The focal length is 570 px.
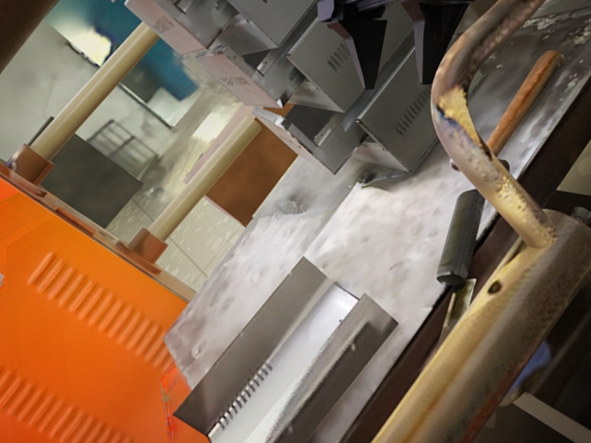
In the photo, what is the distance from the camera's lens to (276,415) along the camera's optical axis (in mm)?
558

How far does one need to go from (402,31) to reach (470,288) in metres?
0.364

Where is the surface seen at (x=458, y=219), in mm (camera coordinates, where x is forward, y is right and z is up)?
(605, 175, 2)

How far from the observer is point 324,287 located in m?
0.741

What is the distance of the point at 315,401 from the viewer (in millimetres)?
572

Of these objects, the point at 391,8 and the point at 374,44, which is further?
the point at 391,8

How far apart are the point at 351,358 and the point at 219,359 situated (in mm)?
199

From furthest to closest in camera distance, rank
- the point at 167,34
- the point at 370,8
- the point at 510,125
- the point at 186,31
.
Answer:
the point at 167,34 > the point at 186,31 > the point at 510,125 > the point at 370,8

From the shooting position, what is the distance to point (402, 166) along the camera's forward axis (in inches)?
30.25

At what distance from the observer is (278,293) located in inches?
28.26

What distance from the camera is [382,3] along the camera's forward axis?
53.3 centimetres

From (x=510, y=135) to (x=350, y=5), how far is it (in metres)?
0.235

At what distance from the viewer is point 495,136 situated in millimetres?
645

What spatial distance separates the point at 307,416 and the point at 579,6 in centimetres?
99.0

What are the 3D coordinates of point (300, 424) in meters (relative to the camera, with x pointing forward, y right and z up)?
(0.570, 0.005, -0.206)

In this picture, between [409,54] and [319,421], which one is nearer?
[319,421]

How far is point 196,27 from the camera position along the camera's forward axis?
69.5cm

